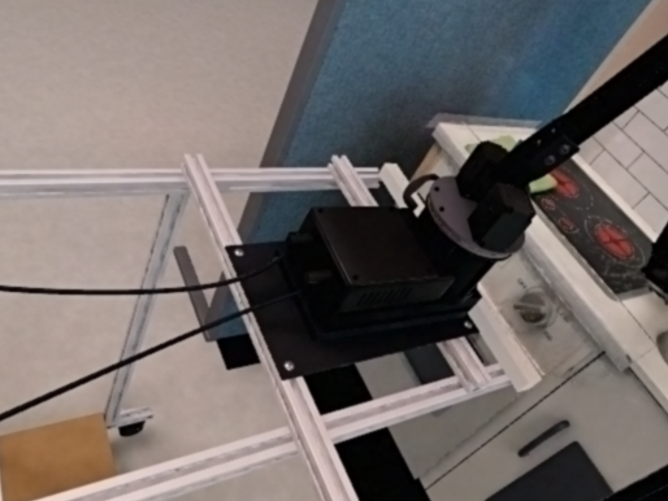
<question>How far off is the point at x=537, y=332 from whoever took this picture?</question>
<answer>The point at x=537, y=332 sits about 726 mm away.</answer>
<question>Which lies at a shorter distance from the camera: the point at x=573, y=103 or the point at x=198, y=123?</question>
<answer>The point at x=573, y=103, by the look of it.</answer>
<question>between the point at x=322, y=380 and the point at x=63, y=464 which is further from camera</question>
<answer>Probably the point at x=322, y=380.</answer>
